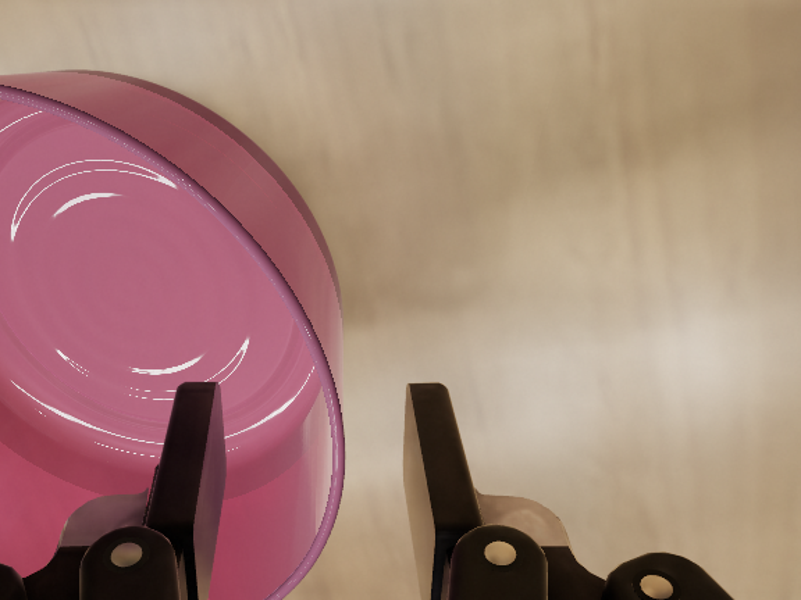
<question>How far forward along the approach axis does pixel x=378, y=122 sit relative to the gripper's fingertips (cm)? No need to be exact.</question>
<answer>About 4 cm.</answer>
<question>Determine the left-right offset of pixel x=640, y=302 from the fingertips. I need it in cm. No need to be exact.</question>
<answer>Right: 6 cm.</answer>
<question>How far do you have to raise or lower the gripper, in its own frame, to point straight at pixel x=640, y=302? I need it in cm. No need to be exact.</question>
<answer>Up: 1 cm.</answer>
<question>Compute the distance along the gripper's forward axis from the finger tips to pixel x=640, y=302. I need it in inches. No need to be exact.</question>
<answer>About 1 in.</answer>
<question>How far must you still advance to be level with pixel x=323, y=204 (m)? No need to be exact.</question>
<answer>About 0.04 m.</answer>
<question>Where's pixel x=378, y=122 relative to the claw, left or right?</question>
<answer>Right.</answer>
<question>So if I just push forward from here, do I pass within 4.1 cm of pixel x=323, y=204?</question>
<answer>Yes.</answer>
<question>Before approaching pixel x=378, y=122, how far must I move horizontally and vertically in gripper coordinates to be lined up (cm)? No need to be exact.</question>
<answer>Right: 1 cm; up: 4 cm.</answer>
